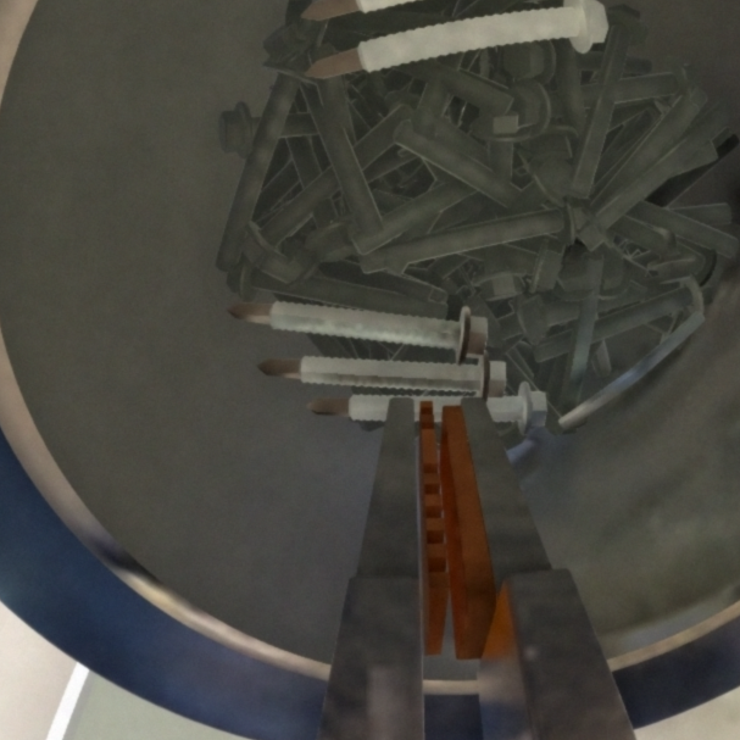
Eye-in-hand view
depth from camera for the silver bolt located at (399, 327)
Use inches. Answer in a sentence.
The camera is separated from the silver bolt located at (399, 327) by 3.6 inches.
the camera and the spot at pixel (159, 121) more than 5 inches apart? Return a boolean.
false
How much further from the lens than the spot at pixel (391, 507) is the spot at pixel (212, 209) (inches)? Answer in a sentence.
The spot at pixel (212, 209) is farther from the camera than the spot at pixel (391, 507) by 1.8 inches.
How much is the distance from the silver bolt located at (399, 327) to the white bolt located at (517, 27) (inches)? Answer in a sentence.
Going straight from the silver bolt located at (399, 327) to the white bolt located at (517, 27) covers 2.5 inches.
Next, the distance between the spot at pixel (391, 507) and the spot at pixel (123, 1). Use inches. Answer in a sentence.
The straight-line distance between the spot at pixel (391, 507) and the spot at pixel (123, 1) is 2.7 inches.
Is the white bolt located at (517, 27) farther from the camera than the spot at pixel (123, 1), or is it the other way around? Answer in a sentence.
For the white bolt located at (517, 27) versus the spot at pixel (123, 1), the deeper object is the white bolt located at (517, 27).
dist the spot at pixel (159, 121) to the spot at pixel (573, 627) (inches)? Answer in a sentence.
Taking depth into account, the spot at pixel (159, 121) and the spot at pixel (573, 627) are 3.5 inches apart.
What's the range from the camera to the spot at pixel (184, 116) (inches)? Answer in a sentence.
Measured from the camera, the spot at pixel (184, 116) is 2.7 inches away.
